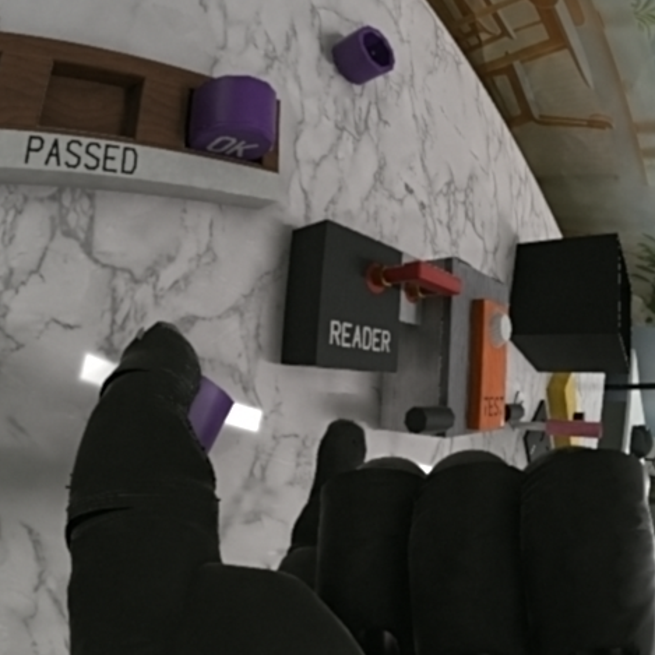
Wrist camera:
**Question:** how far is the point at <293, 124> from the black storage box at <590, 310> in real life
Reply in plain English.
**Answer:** It comes to 14.9 inches.

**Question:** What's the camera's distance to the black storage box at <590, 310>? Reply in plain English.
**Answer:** 16.8 inches, roughly.

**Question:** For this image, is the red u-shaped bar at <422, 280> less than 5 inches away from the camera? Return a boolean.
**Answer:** false

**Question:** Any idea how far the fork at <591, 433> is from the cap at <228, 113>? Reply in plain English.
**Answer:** Roughly 19.0 inches in a straight line.

